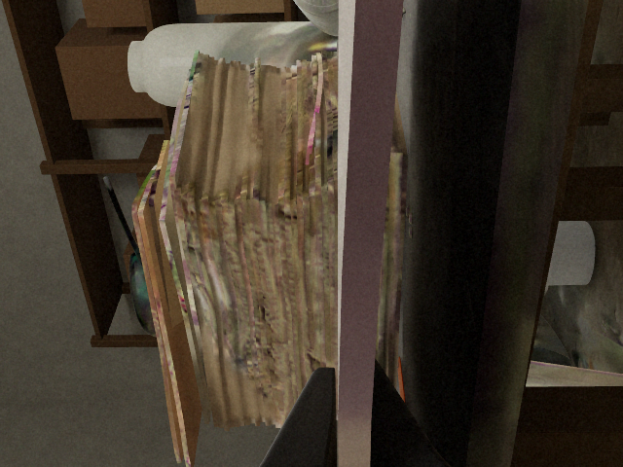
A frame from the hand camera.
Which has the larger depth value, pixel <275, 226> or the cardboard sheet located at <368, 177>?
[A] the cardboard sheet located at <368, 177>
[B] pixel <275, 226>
B
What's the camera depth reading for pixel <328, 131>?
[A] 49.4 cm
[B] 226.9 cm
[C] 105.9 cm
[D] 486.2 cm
A
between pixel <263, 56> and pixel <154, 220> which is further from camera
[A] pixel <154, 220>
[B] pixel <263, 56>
B
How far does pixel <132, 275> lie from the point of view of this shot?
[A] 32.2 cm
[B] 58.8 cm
B
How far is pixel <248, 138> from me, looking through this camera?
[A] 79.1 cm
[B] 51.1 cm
B
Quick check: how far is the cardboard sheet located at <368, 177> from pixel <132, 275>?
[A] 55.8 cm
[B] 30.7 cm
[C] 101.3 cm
A
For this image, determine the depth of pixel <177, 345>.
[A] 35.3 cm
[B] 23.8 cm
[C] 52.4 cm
C
